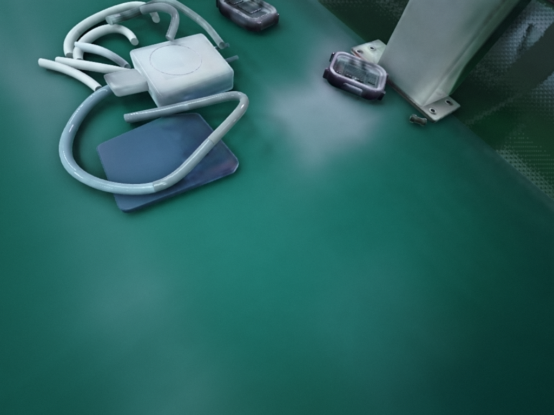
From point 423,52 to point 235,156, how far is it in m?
0.158

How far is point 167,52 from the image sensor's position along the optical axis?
0.173 meters

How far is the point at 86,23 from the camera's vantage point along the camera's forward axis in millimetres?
192

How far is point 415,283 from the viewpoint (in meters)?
0.137

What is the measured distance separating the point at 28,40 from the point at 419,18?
27.1 cm

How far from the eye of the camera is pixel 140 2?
203mm

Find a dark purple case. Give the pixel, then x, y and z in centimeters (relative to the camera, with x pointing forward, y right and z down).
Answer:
(348, 73), at (20.4, 5.6, -10.5)

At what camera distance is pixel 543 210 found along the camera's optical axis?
17.8 cm

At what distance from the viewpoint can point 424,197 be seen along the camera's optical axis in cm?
16.7

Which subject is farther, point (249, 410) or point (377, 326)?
point (377, 326)

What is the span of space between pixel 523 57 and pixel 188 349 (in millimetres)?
433

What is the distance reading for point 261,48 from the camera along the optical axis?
0.718ft

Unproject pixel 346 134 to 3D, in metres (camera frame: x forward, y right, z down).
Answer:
(0.184, 0.049, -0.051)

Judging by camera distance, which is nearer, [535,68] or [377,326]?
[377,326]

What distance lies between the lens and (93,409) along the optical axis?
0.093 m

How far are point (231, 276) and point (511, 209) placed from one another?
0.187 m

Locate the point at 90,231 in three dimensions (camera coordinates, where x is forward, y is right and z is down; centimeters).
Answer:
(12.4, -8.8, 1.1)

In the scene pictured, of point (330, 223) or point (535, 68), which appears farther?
point (535, 68)

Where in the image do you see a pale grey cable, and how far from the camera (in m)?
[123,81], 0.154 m
